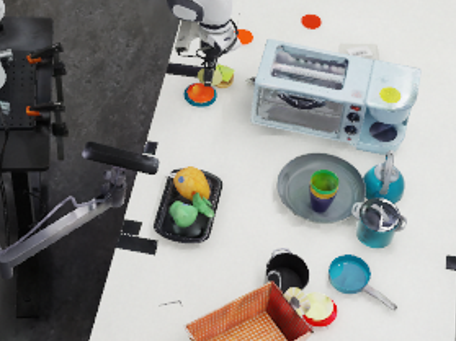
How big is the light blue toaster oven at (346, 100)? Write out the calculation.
Actual span ≈ 44.4 cm
Edge pixels: (255, 82), (410, 113)
Span in the image = sqrt((410 - 255)^2 + (113 - 82)^2) = 158 px
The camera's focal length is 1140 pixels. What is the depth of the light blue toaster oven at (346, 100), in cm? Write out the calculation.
Depth = focal length * actual span / span in the image = 1140 * 44.4 / 158 = 320.4 cm
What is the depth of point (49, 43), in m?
3.427
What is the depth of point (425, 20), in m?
3.710
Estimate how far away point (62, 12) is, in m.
4.642
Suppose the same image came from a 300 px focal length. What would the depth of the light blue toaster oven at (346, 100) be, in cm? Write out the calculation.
Depth = focal length * actual span / span in the image = 300 * 44.4 / 158 = 84.3 cm
